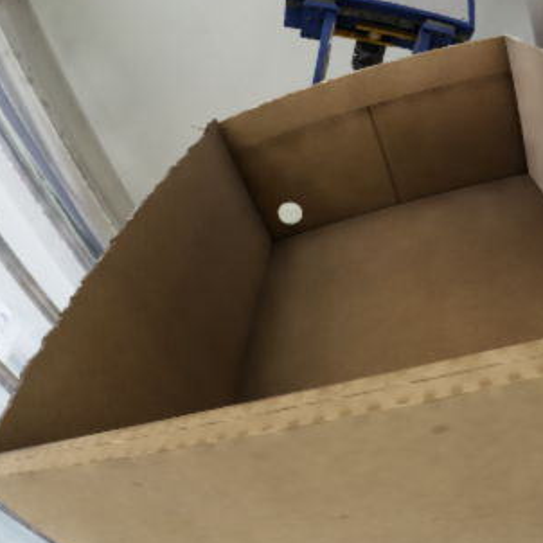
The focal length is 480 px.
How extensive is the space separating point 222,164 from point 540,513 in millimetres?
279

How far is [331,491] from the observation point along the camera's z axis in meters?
0.08

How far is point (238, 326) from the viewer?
27.3 centimetres

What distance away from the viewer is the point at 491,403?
0.06 m

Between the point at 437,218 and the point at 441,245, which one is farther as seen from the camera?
the point at 437,218

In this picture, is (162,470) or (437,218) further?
(437,218)

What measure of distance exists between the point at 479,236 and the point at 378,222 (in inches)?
3.12

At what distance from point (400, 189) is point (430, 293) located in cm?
11.4

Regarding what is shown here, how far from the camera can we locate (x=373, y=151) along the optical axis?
31.8cm

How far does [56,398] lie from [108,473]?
5.9 centimetres

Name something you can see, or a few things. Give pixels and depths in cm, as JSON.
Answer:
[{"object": "brown cardboard box", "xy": [470, 263], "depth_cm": 24.7}]

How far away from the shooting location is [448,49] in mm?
268

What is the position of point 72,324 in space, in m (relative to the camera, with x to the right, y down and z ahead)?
(-0.066, 0.015, 0.152)

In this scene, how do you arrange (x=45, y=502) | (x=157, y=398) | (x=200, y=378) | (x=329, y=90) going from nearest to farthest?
1. (x=45, y=502)
2. (x=157, y=398)
3. (x=200, y=378)
4. (x=329, y=90)

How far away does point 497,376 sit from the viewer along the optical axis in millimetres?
61

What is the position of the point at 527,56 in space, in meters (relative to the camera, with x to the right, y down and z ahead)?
(0.132, -0.126, 0.225)

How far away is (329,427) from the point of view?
0.227ft

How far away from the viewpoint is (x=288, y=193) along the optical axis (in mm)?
345
